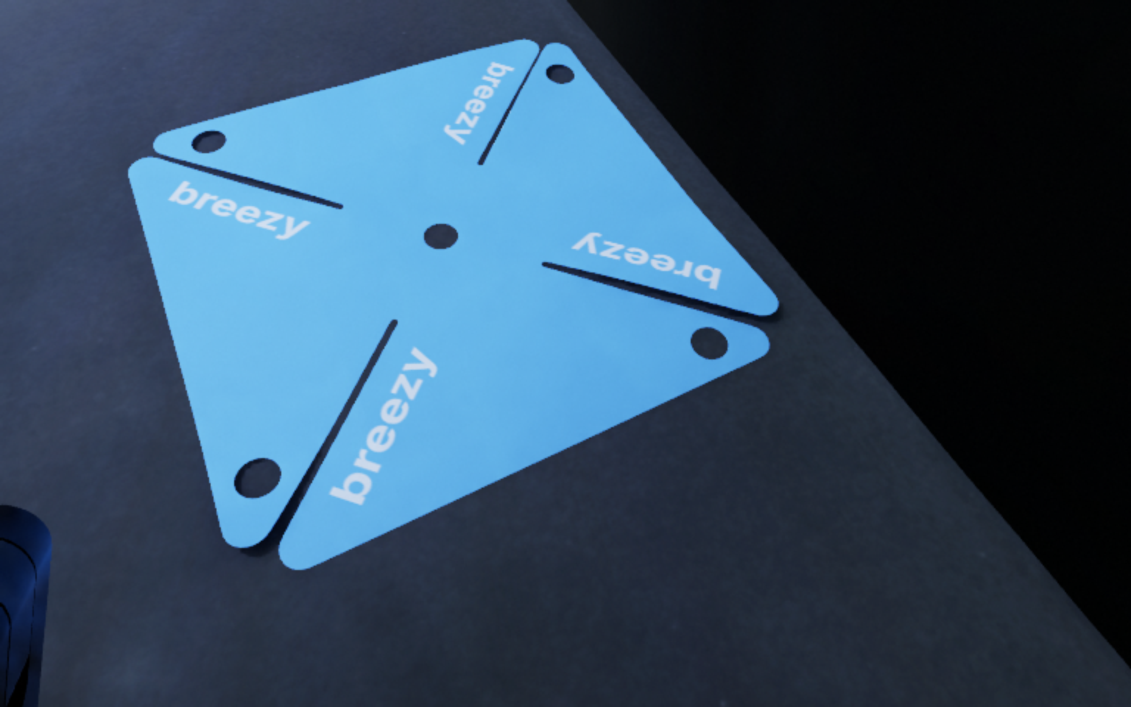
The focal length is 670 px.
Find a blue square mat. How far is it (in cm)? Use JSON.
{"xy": [248, 307], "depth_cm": 25.2}
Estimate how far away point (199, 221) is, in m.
0.27
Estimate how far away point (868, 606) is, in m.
0.21
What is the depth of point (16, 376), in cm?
23.3
